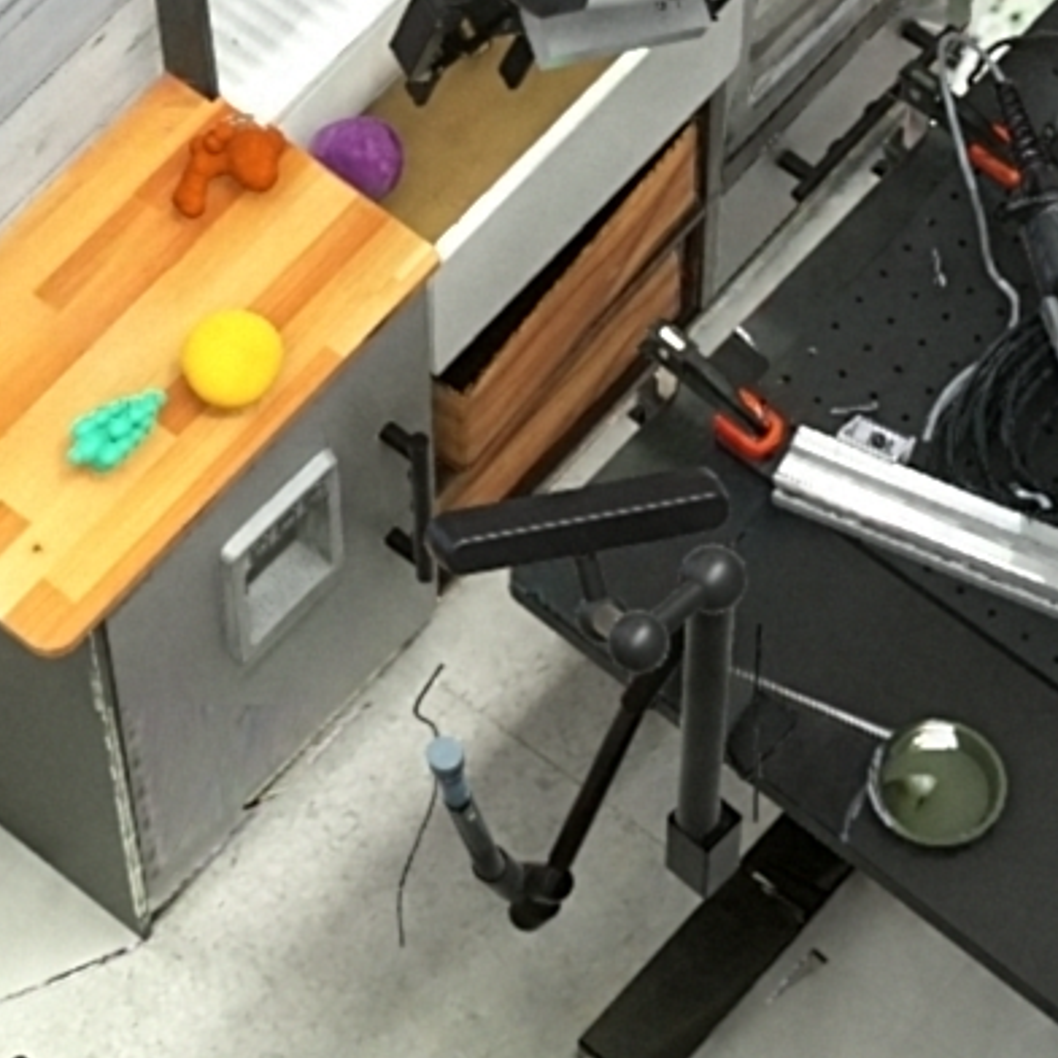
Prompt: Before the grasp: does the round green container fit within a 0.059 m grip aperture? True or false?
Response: false

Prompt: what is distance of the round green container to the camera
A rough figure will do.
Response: 3.1 m

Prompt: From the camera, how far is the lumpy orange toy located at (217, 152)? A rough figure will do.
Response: 3.5 m

